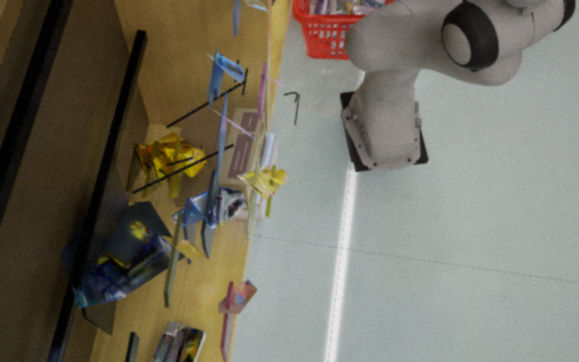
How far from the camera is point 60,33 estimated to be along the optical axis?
925mm

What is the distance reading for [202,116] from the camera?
4.728 feet

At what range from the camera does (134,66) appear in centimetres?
133.1

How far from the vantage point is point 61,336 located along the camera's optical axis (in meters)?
1.122

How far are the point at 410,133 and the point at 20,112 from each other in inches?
38.14

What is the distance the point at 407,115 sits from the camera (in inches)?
63.47

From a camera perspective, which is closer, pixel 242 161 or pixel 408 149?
pixel 242 161

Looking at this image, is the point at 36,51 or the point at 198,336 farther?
the point at 198,336

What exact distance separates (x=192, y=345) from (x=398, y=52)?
69.8 centimetres

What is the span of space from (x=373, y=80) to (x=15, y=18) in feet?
2.690

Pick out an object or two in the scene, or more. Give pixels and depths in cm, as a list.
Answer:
- shiny packet (218, 203): 125.8 cm
- red plastic basket (311, 42): 183.4 cm
- black rail (51, 23): 90.6 cm
- thin hanging strip (224, 114): 112.8 cm

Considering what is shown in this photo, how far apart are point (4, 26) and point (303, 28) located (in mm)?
1002

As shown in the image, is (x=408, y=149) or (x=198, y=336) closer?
(x=198, y=336)

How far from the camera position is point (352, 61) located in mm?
1396

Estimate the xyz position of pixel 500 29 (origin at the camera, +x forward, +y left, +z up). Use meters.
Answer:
(1.058, -0.309, 0.222)

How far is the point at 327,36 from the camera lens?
191.0 cm

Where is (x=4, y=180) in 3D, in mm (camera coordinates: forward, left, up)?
(818, 322, 1)

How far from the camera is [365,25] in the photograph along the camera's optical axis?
136.2 centimetres
